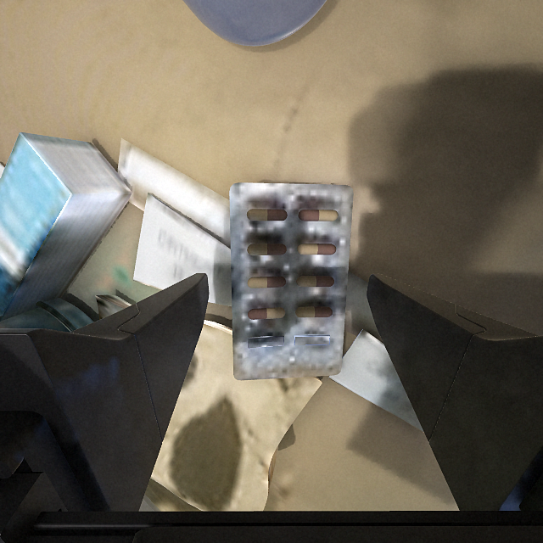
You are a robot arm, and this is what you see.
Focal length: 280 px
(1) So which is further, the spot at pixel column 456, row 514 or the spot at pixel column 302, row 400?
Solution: The spot at pixel column 302, row 400 is the farther one.
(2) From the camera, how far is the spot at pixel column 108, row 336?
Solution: About 6.0 centimeters from the camera.
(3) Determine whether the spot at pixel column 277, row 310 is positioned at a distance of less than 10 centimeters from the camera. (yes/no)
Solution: no
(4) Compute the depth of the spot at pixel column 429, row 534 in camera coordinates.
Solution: Close to 2.8 centimeters.
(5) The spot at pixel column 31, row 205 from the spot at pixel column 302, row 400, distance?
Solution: ~18.3 centimeters
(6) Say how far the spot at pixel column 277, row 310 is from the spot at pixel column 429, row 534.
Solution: Close to 11.4 centimeters.
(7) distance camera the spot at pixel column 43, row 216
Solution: Depth: 15.1 centimeters.
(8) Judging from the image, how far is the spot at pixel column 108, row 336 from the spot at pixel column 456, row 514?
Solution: Estimated: 6.8 centimeters.
